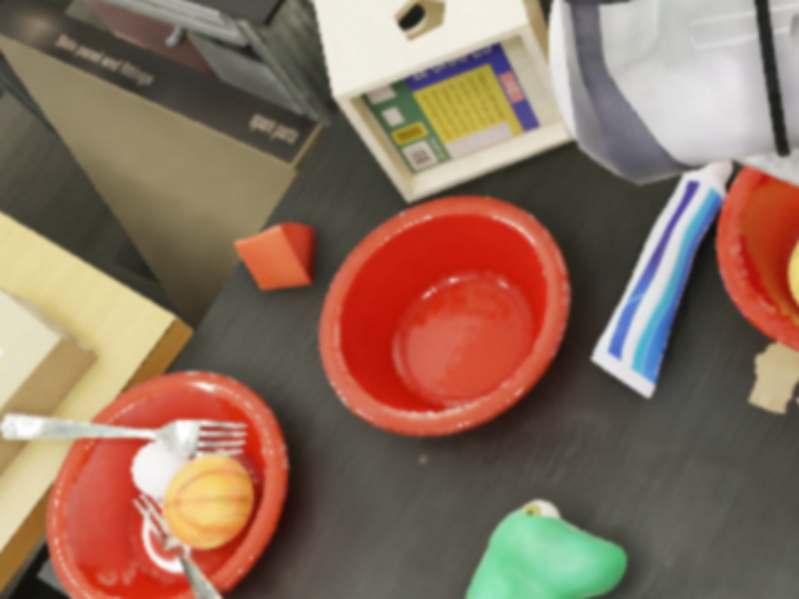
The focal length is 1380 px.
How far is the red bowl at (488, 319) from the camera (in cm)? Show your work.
Physical span ≈ 17.7 cm
Opposite edges: (351, 408), (539, 221)
Span in the image = sqrt((539 - 351)^2 + (408 - 221)^2) = 265 px
Depth = focal length * physical span / span in the image = 1380 * 17.7 / 265 = 92.2 cm
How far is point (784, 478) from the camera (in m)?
0.855
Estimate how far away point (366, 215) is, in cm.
104.4
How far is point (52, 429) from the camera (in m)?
0.967
